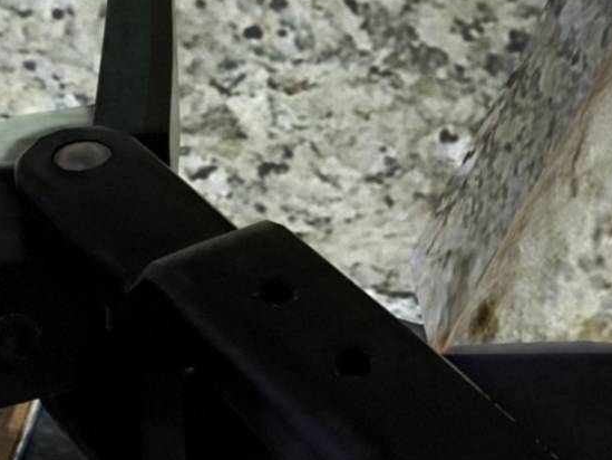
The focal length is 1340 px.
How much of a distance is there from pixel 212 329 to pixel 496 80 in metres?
0.359

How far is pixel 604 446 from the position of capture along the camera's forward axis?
0.090 metres

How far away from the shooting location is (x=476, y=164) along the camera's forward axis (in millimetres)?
438

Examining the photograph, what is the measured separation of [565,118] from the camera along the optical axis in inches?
15.15

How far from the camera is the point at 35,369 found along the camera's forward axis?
117 millimetres

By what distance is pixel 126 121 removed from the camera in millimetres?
124

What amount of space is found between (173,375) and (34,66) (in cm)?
34.1

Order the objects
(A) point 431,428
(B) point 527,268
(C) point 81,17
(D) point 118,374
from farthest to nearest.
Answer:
(C) point 81,17, (B) point 527,268, (D) point 118,374, (A) point 431,428

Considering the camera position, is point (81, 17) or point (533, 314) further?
point (81, 17)

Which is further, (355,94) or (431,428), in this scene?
(355,94)

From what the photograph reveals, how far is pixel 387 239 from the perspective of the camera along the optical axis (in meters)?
0.469

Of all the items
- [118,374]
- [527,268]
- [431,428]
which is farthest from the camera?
[527,268]

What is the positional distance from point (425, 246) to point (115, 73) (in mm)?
335

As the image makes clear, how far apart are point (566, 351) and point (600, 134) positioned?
0.235 metres

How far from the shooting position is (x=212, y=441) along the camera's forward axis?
0.100 meters

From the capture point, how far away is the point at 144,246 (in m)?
0.103

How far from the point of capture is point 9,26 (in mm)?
414

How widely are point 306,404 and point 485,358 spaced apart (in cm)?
2.0

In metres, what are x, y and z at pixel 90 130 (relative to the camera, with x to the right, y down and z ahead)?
(-0.019, -0.009, 0.118)

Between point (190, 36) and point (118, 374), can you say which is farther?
point (190, 36)

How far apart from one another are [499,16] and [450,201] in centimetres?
6.4

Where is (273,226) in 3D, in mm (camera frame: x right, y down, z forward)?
(-2, 0, 99)

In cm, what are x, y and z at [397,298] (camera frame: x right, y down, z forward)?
(3.3, 2.4, 48.4)
